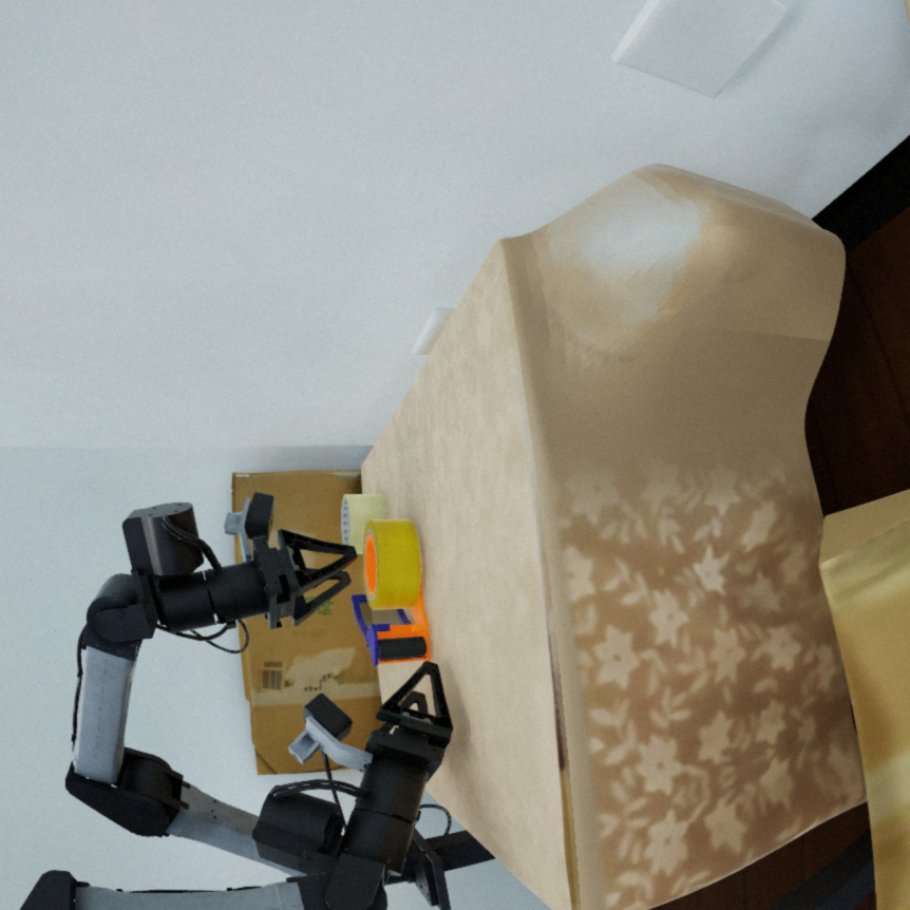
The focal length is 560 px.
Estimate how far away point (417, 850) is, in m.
0.556
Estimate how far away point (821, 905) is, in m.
0.256
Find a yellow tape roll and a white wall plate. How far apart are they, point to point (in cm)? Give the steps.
Yellow tape roll: at (395, 545), depth ≈ 57.4 cm
White wall plate: at (679, 33), depth ≈ 27.1 cm
Offset in the image plane ≈ 42.6 cm
Depth offset = 57.4 - 27.1 = 30.3 cm
Total distance = sqrt(offset in the image plane^2 + depth offset^2) = sqrt(42.6^2 + 30.3^2) = 52.3 cm
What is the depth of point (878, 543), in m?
0.249
